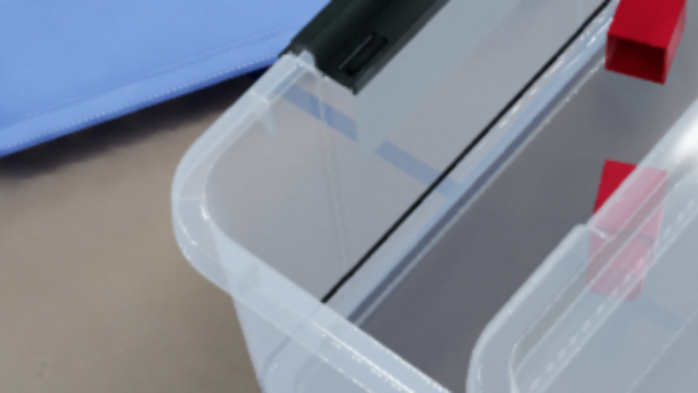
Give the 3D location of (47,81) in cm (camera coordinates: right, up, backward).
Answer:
(-15.2, 5.8, -134.4)

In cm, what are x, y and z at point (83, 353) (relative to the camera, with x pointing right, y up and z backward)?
(-12.5, -7.4, -126.2)

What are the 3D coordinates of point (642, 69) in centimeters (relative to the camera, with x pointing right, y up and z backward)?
(14.8, 6.4, -133.4)

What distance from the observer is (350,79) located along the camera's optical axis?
1141 mm

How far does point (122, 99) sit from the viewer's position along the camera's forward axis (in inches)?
51.25

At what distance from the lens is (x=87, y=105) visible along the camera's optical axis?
1300mm

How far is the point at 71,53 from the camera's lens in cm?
135.3

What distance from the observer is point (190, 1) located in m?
1.369

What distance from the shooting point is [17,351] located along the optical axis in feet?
4.146

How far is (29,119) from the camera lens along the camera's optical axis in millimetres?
1297

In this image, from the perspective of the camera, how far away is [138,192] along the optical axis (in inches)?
51.56

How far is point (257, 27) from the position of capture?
1359mm
